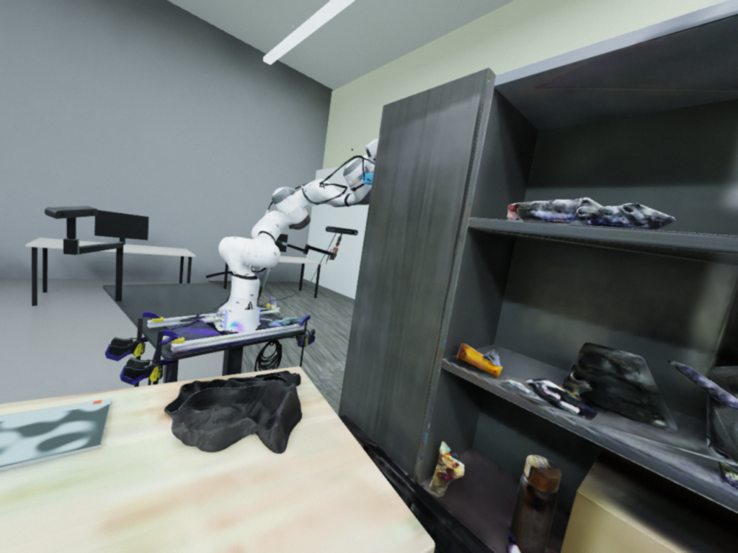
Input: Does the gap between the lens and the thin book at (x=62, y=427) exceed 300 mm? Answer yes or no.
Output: Yes.
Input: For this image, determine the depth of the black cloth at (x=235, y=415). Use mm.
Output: Roughly 595 mm.
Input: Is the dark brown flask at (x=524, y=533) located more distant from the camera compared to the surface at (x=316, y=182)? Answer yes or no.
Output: No.
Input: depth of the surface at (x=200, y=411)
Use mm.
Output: Roughly 573 mm.
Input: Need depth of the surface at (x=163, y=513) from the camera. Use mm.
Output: Roughly 407 mm.
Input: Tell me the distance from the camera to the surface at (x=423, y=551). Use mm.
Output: Roughly 409 mm.
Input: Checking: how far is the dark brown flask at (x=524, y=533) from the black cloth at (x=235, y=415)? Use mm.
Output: Roughly 664 mm.
